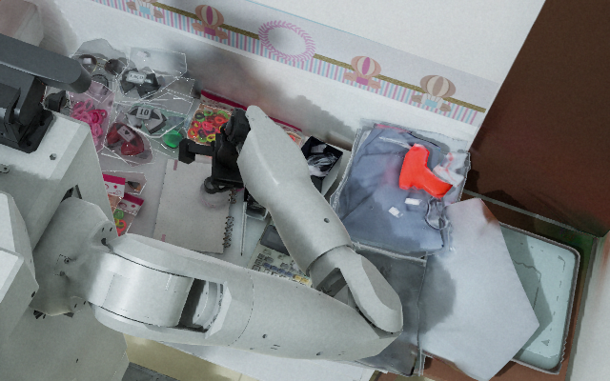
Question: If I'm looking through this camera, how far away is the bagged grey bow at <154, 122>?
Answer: 176 centimeters

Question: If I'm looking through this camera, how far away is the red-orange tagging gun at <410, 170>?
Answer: 164 centimeters

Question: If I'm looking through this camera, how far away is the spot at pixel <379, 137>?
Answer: 168 centimeters

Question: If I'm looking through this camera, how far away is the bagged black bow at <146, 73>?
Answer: 180 centimeters

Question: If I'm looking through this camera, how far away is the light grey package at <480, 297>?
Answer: 159 centimeters

